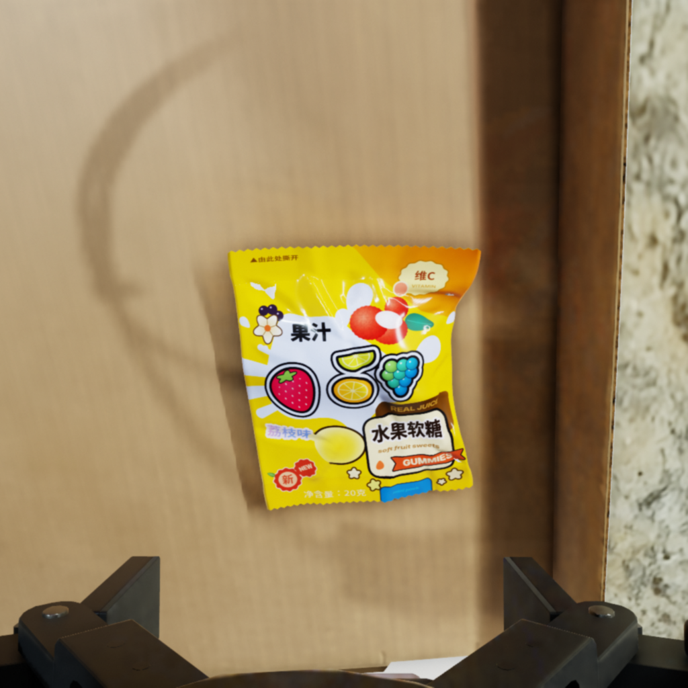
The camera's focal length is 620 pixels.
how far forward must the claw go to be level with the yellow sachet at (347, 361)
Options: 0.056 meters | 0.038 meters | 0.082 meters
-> 0.056 meters
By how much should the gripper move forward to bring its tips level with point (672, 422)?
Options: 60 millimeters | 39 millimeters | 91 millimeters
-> 91 millimeters
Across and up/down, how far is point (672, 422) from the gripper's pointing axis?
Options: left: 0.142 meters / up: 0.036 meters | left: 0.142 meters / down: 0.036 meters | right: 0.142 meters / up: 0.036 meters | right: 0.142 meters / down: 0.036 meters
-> right: 0.142 meters / up: 0.036 meters
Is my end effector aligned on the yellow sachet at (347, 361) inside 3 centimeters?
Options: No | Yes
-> No
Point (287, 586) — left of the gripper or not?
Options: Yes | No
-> Yes
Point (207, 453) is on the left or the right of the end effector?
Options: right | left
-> left
